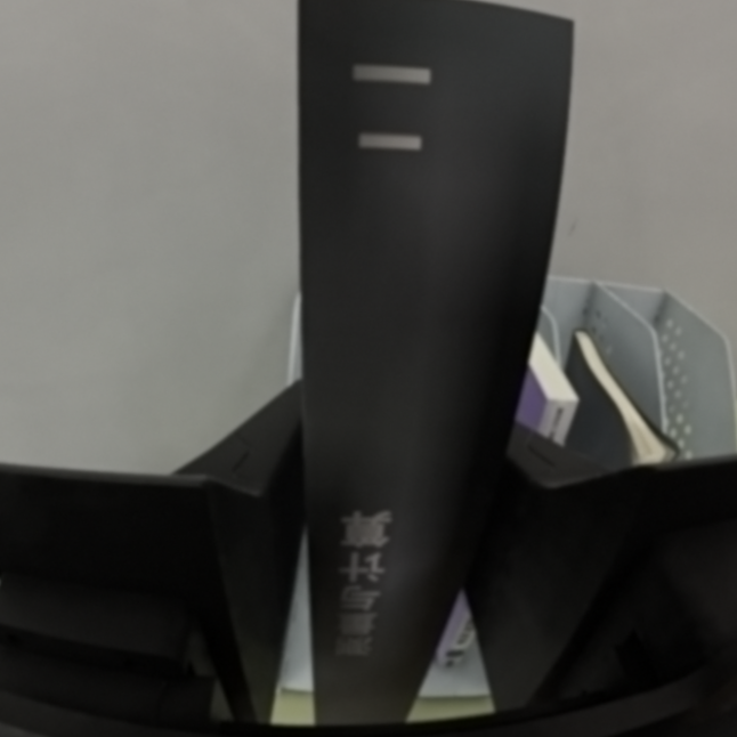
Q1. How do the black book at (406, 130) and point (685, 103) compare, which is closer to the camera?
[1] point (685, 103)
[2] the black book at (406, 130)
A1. [2]

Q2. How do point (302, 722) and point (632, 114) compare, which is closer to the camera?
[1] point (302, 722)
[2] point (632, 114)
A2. [1]

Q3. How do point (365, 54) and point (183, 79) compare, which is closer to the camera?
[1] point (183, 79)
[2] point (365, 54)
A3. [2]

